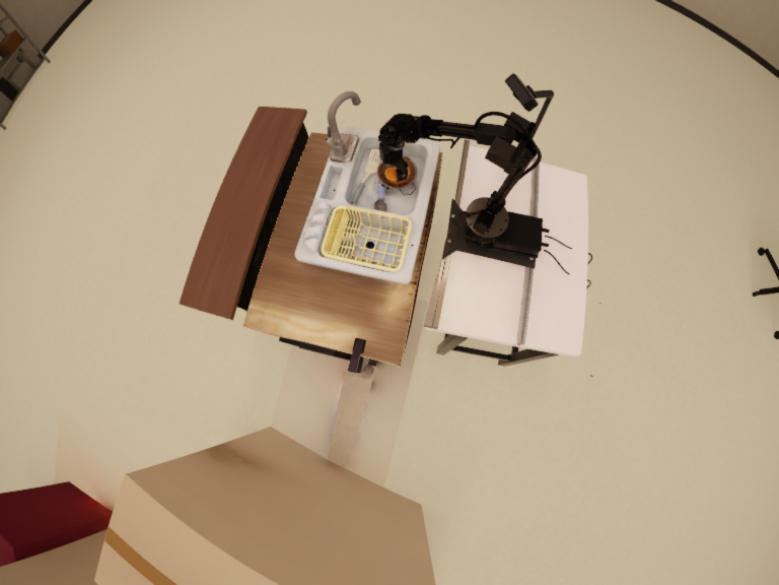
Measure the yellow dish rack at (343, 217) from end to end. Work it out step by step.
Actual span ~ 18.9 cm
Opposite edges: (326, 229), (407, 246)
Span in pixels = sqrt((407 - 326)**2 + (246 - 229)**2) = 83 px
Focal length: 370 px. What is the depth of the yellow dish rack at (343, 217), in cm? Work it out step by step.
Distance = focal length * actual span / span in pixels = 370 * 18.9 / 83 = 84.3 cm
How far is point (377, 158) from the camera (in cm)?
93.1
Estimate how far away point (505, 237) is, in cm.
85.9
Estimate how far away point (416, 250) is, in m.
0.81
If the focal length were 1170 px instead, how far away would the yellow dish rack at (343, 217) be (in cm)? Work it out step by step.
Distance = focal length * actual span / span in pixels = 1170 * 18.9 / 83 = 266.4 cm
